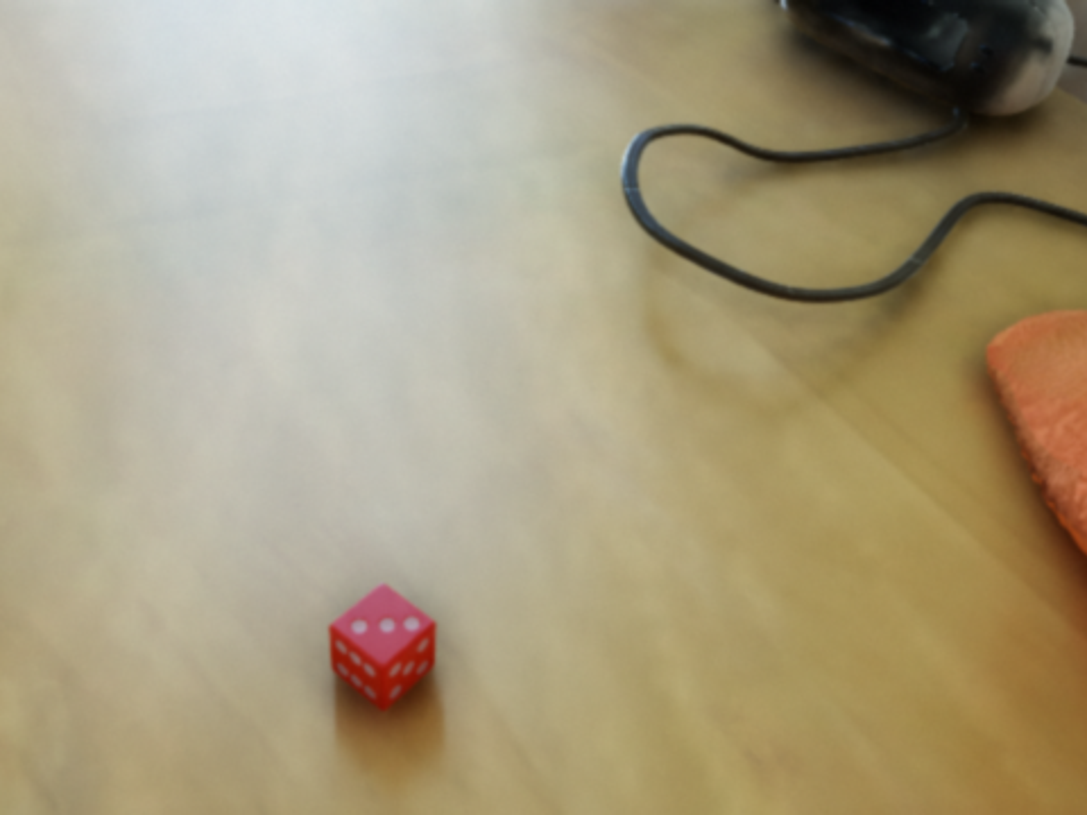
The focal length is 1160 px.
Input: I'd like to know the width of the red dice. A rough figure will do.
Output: about 2cm
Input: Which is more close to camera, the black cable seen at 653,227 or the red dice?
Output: the red dice
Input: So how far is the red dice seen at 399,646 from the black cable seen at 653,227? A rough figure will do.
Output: about 14cm
